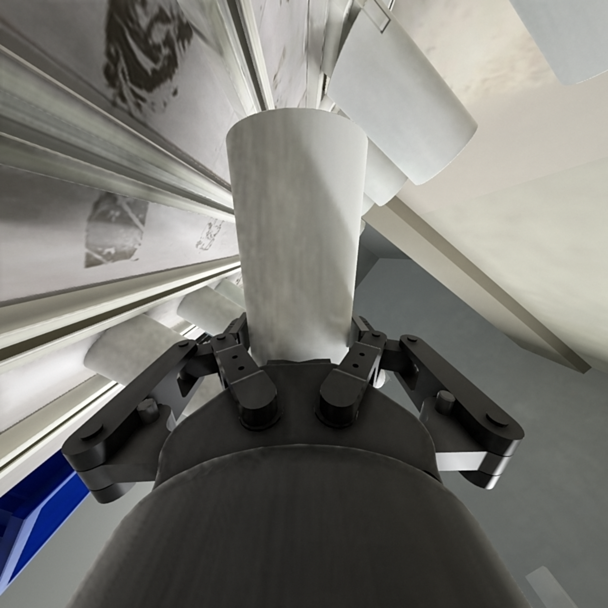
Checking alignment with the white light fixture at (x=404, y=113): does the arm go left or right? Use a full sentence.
The side of the gripper that the white light fixture at (x=404, y=113) is on is the right.
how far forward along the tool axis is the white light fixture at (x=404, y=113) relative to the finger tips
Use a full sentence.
To be level with the white light fixture at (x=404, y=113), the gripper must still advance 114 millimetres.
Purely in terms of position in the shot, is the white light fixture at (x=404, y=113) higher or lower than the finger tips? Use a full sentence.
In the shot, the white light fixture at (x=404, y=113) appears higher than the finger tips.
